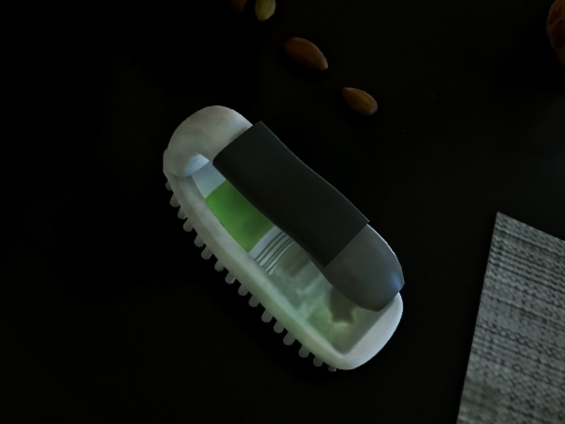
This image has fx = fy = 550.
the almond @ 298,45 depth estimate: 10.2 inches
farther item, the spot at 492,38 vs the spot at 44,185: the spot at 492,38
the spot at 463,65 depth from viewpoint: 11.3 inches
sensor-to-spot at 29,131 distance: 8.8 inches
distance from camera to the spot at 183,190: 7.9 inches
